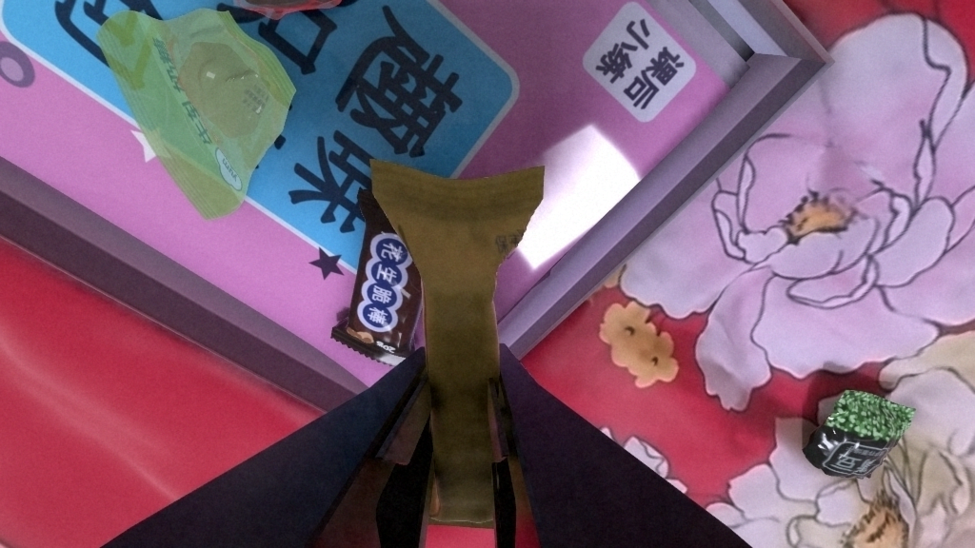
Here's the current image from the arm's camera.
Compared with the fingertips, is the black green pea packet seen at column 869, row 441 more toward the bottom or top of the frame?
bottom
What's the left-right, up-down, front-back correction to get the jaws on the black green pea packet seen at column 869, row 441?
right: 7.3 inches, down: 3.1 inches, forward: 1.9 inches
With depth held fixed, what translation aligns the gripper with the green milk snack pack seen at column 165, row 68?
left: 4.5 inches, up: 3.1 inches
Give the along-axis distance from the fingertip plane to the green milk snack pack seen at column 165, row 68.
approximately 3.0 inches
